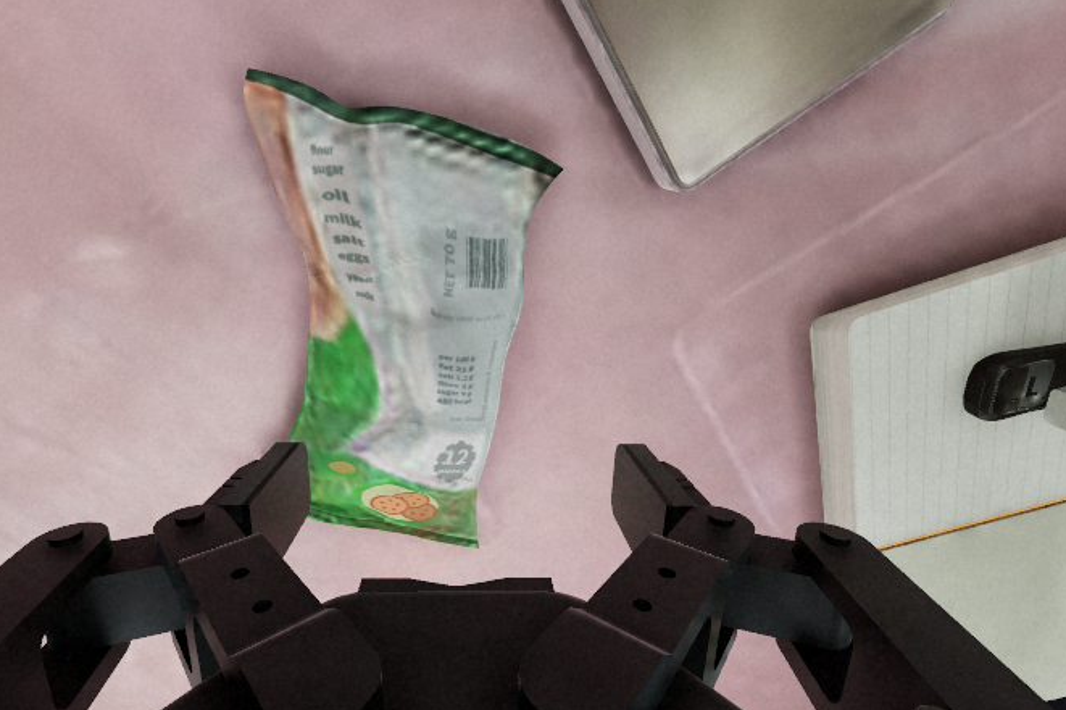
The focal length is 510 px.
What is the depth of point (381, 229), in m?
0.190
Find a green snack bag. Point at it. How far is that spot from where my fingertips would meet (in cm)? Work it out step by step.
Where the fingertips would meet: pixel (462, 466), depth ≈ 14.9 cm
Green snack bag: pixel (381, 231), depth ≈ 19.0 cm
Ahead = object depth - fingertip depth = 19.0 - 14.9 = 4.1 cm
Right of the fingertips ≈ -3.2 cm
Down from the fingertips ≈ -8.0 cm
Straight-line distance = √(ahead² + right² + down²) = √(4.1² + (-3.2)² + (-8.0)²) = 9.5 cm
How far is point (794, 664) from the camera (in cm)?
9.4
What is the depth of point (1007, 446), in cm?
24.2
